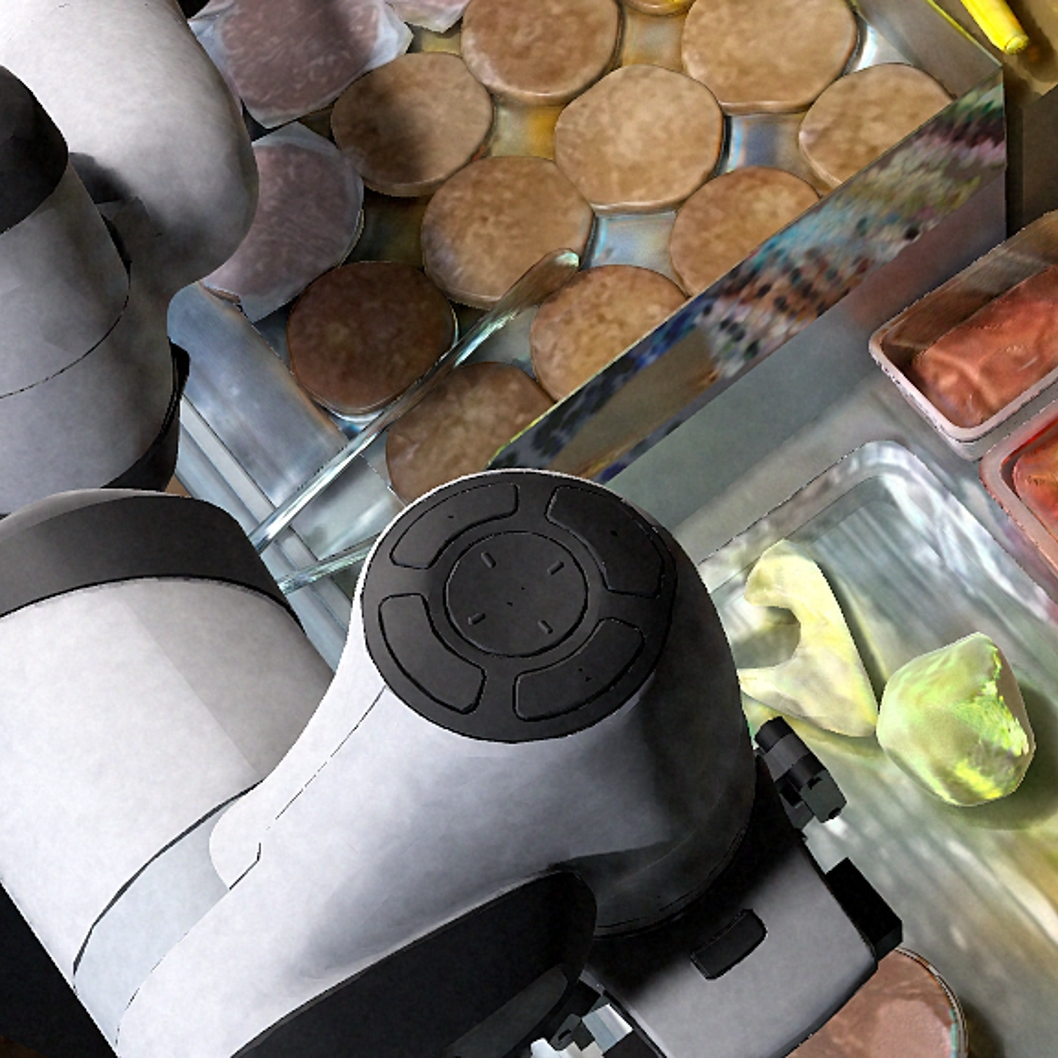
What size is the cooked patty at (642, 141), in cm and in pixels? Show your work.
Physical size: about 10.1 cm
Opposite edges: (578, 191), (710, 90)
Apparent size = sqrt((710 - 578)^2 + (191 - 90)^2) = 166 px
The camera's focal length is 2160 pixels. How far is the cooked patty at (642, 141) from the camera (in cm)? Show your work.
Distance from the camera = focal length * physical size / apparent size = 2160 * 10.1 / 166 = 131.4 cm
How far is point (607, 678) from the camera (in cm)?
47.1
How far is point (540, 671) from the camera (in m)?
0.469
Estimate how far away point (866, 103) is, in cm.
127.1
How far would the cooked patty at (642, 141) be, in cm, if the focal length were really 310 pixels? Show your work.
Distance from the camera = focal length * physical size / apparent size = 310 * 10.1 / 166 = 18.9 cm
